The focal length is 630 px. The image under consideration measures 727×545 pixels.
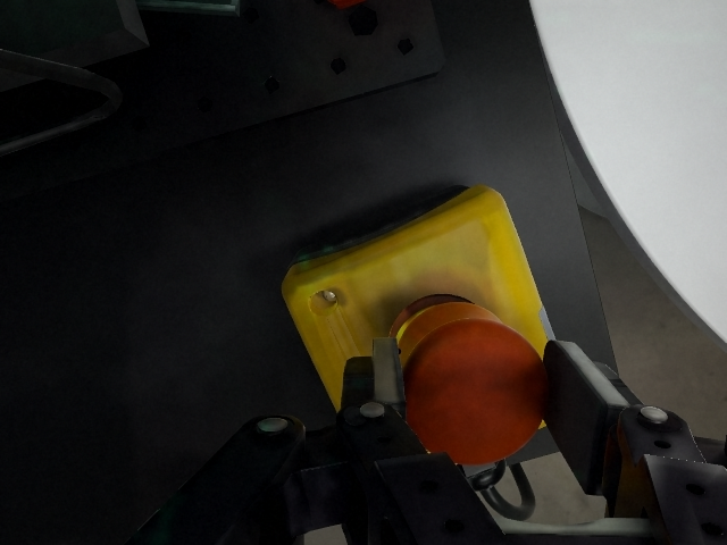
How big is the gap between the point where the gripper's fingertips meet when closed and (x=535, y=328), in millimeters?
43

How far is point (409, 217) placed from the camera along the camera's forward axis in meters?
0.209

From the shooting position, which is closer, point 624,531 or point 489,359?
point 624,531

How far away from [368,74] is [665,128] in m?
0.245

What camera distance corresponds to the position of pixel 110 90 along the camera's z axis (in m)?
0.196

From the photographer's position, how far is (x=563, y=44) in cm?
38.4

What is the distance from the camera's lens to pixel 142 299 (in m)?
0.253

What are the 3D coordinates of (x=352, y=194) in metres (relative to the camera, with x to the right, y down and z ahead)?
(-0.004, -0.031, 0.249)

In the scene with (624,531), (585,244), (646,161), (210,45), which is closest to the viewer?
(624,531)

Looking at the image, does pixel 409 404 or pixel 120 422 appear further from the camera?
pixel 120 422

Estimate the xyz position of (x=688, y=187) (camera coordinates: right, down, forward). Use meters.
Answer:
(0.204, -0.053, 0.396)

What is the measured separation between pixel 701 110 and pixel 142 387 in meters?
0.358

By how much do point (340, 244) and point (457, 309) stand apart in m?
0.055

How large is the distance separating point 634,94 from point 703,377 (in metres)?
0.921

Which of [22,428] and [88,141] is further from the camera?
[22,428]

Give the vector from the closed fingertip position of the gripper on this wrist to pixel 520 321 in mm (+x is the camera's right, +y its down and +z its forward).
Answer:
(22, -11, 30)

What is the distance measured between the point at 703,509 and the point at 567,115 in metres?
0.340

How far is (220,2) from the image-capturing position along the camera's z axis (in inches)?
8.23

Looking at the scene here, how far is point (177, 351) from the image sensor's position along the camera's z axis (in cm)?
25.6

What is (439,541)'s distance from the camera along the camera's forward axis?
80mm

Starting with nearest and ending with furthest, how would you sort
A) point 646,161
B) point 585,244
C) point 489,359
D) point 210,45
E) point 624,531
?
point 624,531 < point 489,359 < point 210,45 < point 585,244 < point 646,161

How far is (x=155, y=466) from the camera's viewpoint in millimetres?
262

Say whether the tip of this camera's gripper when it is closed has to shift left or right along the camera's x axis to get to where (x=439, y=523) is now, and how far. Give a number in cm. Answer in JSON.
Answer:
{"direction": "left", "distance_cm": 1.8}

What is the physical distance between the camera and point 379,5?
22.8 cm

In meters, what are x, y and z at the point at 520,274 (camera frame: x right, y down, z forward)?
(0.050, 0.001, 0.201)

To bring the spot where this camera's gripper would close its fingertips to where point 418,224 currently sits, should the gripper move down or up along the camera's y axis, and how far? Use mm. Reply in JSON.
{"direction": "up", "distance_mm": 42}

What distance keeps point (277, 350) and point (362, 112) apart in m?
0.100
